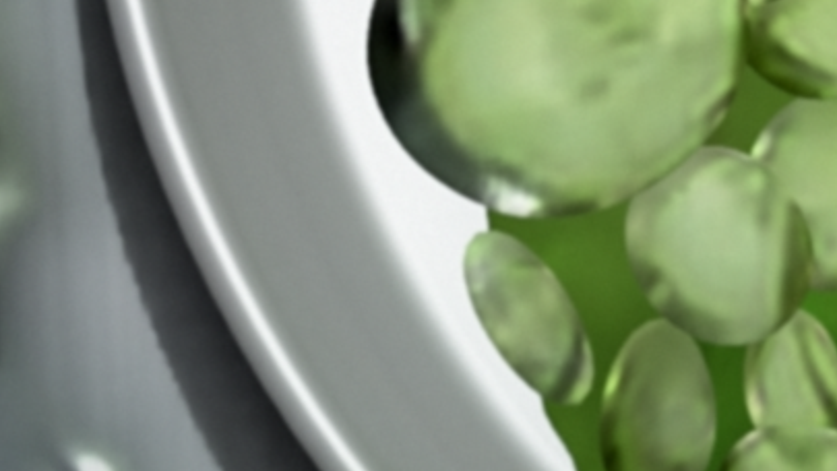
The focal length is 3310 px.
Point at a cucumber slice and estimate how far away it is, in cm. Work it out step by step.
Pixel: (730, 275)
Edges: (667, 177), (780, 328)
Apparent size = √((780 - 667)² + (328 - 177)²) = 189 px
Real size ≈ 2.1 cm
Depth = focal length × real size / apparent size = 3310 × 2.1 / 189 = 36.8 cm
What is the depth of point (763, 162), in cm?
36.4
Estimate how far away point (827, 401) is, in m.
0.381
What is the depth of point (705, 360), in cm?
37.6
